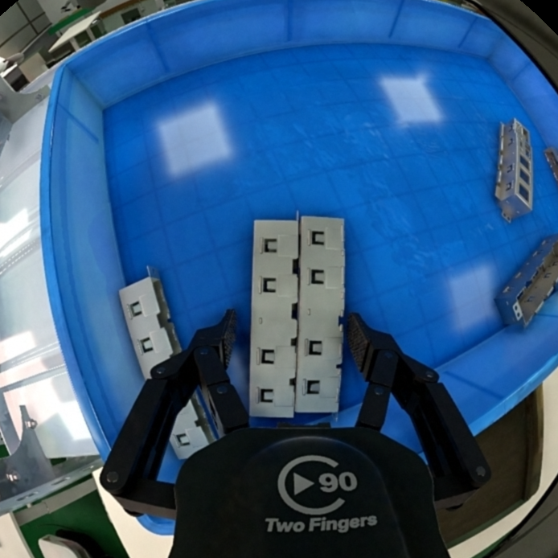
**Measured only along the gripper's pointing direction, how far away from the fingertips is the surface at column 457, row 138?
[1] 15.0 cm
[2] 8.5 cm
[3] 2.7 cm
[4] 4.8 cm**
[2] 8.5 cm

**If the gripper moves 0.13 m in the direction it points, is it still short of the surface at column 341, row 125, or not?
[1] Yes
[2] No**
[2] No

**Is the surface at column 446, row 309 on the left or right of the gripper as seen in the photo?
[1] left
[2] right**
[2] right

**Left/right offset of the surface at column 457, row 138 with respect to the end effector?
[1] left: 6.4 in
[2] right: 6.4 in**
[2] right: 6.4 in

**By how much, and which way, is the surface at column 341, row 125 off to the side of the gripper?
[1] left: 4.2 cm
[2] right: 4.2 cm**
[2] right: 4.2 cm

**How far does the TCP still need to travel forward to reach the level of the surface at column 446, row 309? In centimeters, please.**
0.8 cm

